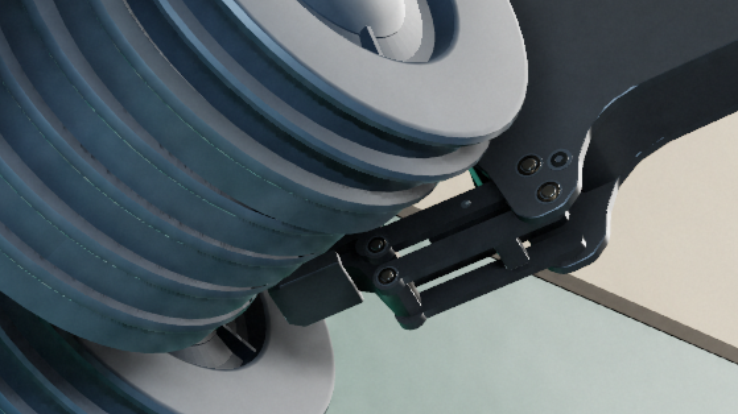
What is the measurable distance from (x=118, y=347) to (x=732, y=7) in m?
0.167

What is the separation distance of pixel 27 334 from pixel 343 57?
13.3 cm

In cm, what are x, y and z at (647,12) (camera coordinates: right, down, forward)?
(6.6, -4.6, 130.4)

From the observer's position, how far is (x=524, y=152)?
4.244 feet

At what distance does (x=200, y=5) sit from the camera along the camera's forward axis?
3.996 ft

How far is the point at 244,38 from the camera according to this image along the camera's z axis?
1.215 m

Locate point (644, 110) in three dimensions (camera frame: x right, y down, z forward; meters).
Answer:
(0.065, -0.023, 1.300)

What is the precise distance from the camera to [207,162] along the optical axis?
1.227 m

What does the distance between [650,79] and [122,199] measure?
13.9cm

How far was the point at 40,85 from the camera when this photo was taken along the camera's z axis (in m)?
1.233

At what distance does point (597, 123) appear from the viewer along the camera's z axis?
1293 mm

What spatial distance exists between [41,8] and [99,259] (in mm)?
59

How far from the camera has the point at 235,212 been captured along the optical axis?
4.052 feet

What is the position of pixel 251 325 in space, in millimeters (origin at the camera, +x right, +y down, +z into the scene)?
(-29, 30, 1372)

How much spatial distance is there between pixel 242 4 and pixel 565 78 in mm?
119

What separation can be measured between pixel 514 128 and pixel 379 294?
0.166 feet

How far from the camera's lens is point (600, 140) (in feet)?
4.253

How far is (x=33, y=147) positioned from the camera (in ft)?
4.051
